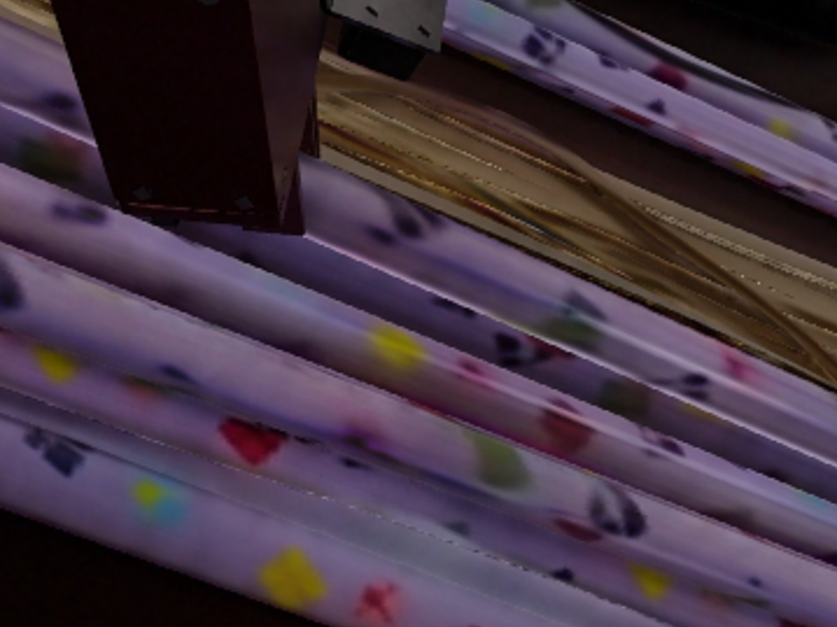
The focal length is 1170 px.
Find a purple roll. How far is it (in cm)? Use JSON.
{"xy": [332, 206], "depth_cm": 40.4}
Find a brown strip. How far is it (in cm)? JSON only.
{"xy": [353, 166], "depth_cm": 54.0}
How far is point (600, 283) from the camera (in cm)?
58.1
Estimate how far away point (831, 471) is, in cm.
52.1
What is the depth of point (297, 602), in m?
0.424
